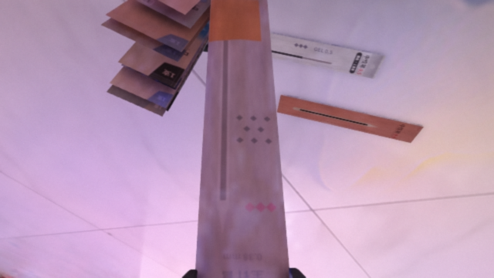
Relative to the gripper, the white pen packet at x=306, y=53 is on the right.
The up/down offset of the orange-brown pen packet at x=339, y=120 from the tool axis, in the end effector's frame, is 1.6 cm down.
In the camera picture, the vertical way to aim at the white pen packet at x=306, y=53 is up.
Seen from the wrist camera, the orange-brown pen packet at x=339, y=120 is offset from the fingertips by 12.7 cm to the right.
